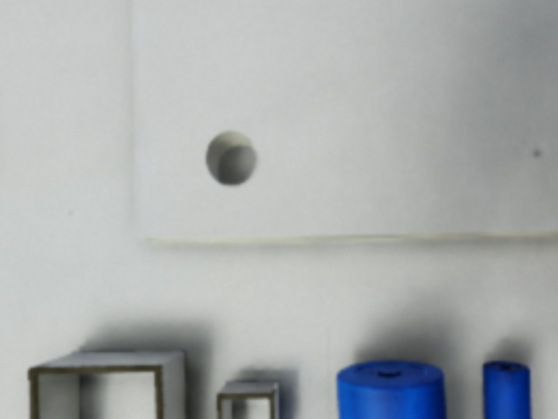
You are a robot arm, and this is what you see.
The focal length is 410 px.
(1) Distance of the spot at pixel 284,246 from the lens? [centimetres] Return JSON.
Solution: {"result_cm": 14.2}
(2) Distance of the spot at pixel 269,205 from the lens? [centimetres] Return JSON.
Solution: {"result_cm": 13.1}
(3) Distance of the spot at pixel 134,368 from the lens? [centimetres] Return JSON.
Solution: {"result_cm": 12.3}
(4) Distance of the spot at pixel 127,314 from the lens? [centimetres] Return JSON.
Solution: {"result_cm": 14.7}
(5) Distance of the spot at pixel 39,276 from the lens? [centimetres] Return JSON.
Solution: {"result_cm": 15.4}
